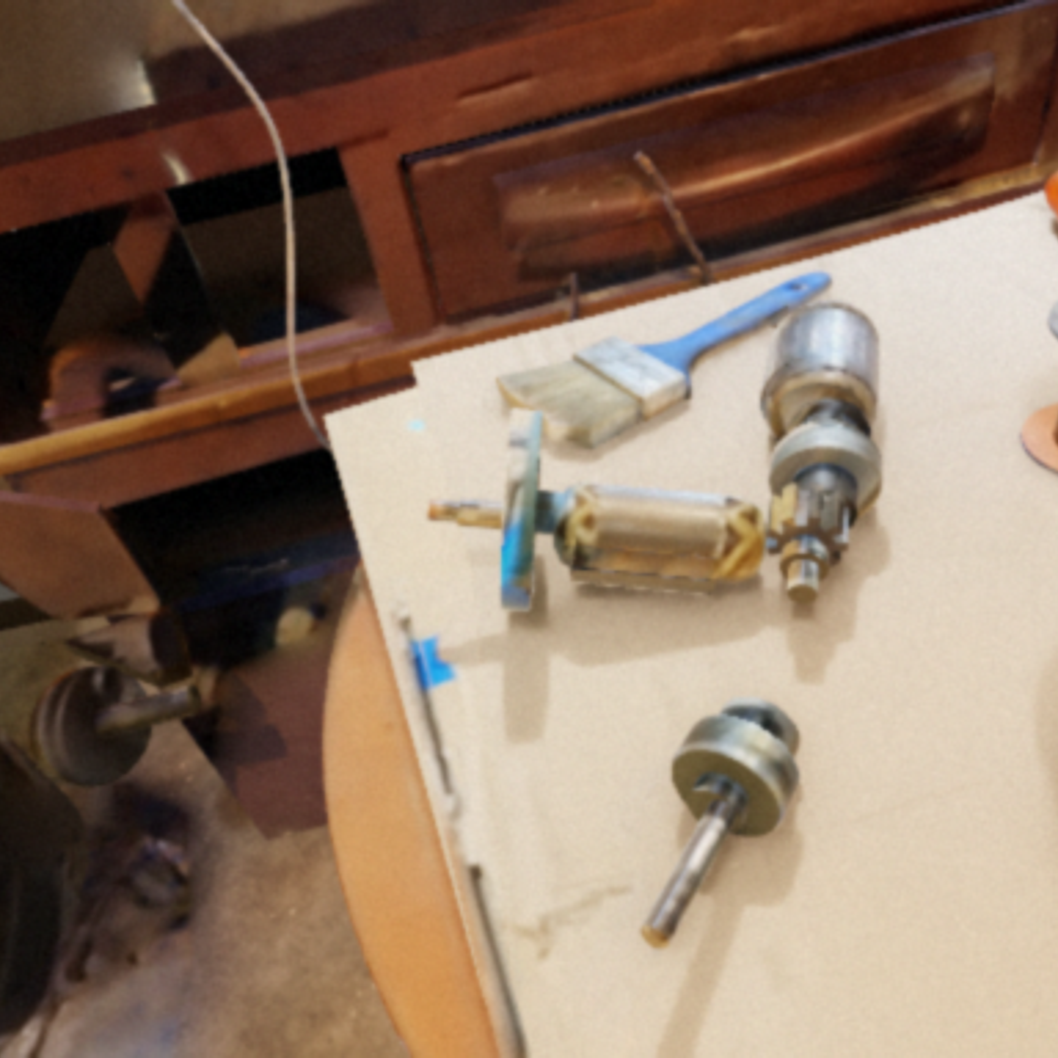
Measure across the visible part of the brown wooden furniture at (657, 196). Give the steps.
True span ≈ 48.3 cm
Edge pixels: (430, 254), (1043, 100)
Span in the image = √((1043 - 430)² + (254 - 100)²) = 632 px
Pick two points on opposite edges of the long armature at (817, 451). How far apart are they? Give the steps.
True span ≈ 4.2 cm
Edge pixels: (771, 453), (878, 449)
Span in the image = √((878 - 771)² + (453 - 449)²) = 107 px
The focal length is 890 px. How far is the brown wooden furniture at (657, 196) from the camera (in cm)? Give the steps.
Depth = focal length × true span / span in the image = 890 × 48.3 / 632 = 68.0 cm
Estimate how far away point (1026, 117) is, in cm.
68.4
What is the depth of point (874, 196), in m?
0.703
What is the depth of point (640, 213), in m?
0.673
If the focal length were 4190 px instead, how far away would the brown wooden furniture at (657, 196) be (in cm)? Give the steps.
Depth = focal length × true span / span in the image = 4190 × 48.3 / 632 = 320.2 cm
